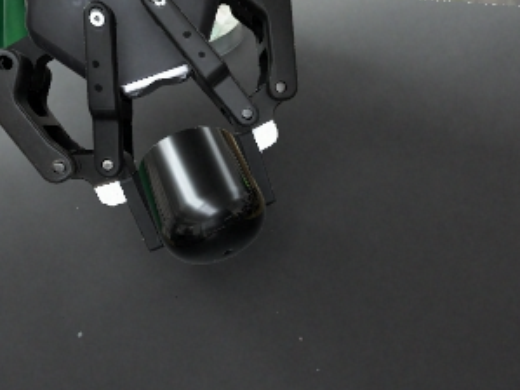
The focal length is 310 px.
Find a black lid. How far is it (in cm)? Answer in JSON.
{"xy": [200, 206], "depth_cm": 12.6}
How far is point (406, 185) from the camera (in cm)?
18.8
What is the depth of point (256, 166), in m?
0.15
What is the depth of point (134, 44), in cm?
13.2
